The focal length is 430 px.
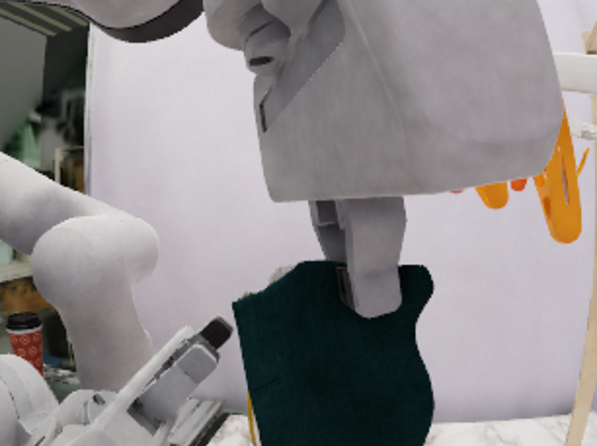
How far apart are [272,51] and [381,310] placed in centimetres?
10.5

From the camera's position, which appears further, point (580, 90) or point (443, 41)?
point (580, 90)

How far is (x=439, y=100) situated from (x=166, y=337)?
0.87m

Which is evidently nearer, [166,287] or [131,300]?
[131,300]

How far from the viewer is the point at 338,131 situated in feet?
0.37

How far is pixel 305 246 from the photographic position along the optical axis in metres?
0.79

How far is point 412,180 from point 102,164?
2.986 ft

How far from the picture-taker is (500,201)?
8.91 inches

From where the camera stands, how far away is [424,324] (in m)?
0.75

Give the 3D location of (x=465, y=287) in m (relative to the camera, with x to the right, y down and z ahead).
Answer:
(0.299, 0.114, 0.731)

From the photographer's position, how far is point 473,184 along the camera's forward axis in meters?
0.08

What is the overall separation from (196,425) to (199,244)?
350 mm

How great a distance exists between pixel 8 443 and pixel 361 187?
33.7 centimetres

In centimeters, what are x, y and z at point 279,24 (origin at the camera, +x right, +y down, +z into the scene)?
(-0.6, -6.9, 14.0)

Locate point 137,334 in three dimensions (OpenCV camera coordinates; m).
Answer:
(-0.200, 0.138, 0.502)

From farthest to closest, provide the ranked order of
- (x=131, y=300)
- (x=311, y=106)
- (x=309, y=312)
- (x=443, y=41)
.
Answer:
(x=131, y=300), (x=309, y=312), (x=311, y=106), (x=443, y=41)

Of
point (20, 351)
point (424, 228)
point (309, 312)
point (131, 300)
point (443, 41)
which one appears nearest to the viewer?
point (443, 41)

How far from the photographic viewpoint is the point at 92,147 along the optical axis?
87.0 cm

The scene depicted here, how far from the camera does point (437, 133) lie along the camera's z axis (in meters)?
0.07

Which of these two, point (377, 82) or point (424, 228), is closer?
point (377, 82)

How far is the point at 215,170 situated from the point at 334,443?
68.6 cm

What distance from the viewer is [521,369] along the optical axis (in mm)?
710

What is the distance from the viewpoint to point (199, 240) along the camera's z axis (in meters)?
0.82
